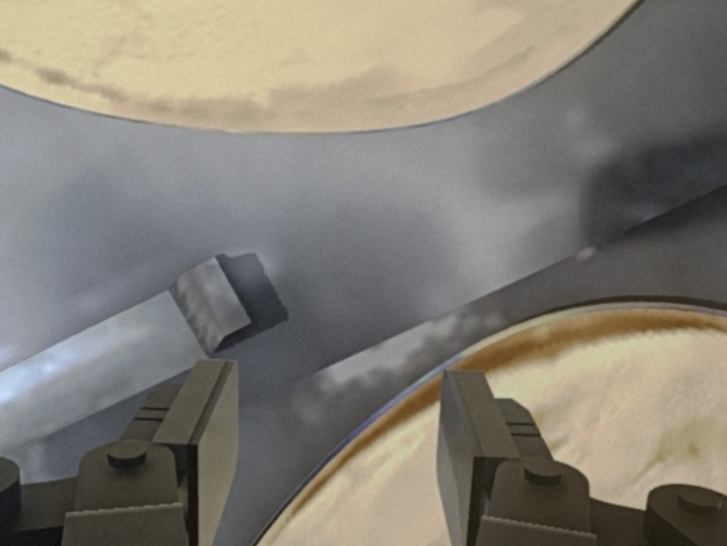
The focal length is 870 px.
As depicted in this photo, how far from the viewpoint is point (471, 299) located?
0.752 ft

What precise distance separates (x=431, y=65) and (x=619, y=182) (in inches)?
2.21

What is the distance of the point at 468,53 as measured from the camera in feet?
0.684

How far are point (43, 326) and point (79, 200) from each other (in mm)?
37

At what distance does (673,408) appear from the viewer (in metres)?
0.234

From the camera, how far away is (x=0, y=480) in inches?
4.19

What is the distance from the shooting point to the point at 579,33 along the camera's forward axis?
20.7 centimetres

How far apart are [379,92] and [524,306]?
69 millimetres

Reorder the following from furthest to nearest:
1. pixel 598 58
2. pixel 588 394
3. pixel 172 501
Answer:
pixel 588 394, pixel 598 58, pixel 172 501

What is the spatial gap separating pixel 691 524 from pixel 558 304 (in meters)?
0.130

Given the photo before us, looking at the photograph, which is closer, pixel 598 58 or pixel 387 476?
pixel 598 58

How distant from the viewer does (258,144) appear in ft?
0.719

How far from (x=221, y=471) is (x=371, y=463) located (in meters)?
0.101

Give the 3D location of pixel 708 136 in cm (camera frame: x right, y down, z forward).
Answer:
(8.5, -3.4, 21.7)

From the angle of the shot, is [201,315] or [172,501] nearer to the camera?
[172,501]

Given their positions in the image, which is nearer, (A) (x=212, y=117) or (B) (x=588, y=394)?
(A) (x=212, y=117)

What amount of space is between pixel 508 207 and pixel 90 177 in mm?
106

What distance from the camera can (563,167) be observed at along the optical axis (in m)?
0.220

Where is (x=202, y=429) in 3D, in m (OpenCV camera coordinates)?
(-0.023, 0.023, 0.125)

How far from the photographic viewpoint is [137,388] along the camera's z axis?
0.217 m

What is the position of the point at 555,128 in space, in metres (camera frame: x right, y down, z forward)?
(0.047, -0.036, 0.217)

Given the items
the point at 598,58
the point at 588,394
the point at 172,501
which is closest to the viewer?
the point at 172,501

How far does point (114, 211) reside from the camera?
22.4 centimetres
